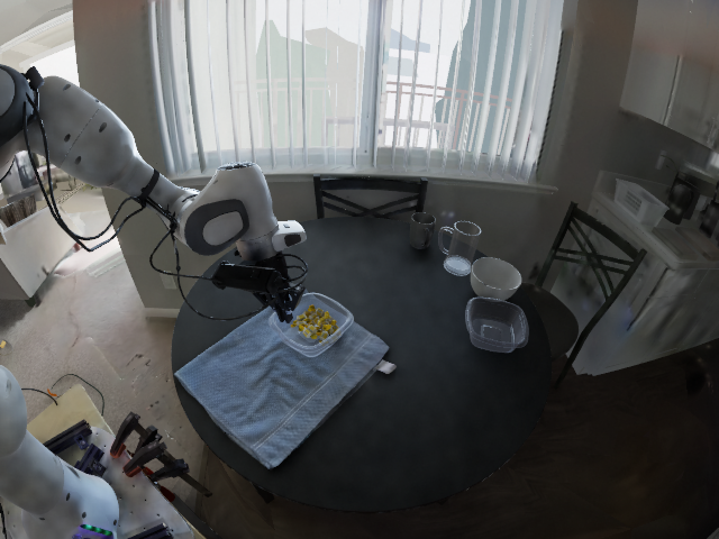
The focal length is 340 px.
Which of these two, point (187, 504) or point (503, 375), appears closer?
point (503, 375)

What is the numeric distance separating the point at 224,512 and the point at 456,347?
108.6 centimetres

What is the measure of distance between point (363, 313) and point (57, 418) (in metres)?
0.85

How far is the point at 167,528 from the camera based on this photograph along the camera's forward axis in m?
0.39

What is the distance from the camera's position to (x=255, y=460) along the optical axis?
559mm

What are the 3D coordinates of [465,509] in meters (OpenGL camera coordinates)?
(0.424, -0.957, -1.075)

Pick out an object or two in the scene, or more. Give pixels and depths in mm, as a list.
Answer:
- grey mug [421, 231]: 1128 mm
- clear glass mug [462, 236]: 989 mm
- chair [549, 305]: 1395 mm
- blue grey towel [243, 403]: 652 mm
- white bowl [494, 277]: 1031 mm
- empty clear plastic container [488, 334]: 863 mm

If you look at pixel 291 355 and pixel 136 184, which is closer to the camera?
pixel 136 184

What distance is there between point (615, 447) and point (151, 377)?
7.919ft

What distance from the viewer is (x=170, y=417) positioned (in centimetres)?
130.5

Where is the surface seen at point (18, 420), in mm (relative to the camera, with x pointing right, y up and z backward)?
(-335, -149, -188)

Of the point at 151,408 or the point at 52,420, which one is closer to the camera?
the point at 52,420

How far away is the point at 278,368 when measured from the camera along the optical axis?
0.73 meters

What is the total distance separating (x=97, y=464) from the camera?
1.475 feet

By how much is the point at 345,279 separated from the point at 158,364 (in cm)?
122.9

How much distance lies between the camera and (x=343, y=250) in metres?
1.14

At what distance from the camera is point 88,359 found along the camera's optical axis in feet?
4.79

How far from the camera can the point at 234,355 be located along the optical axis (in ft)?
2.48
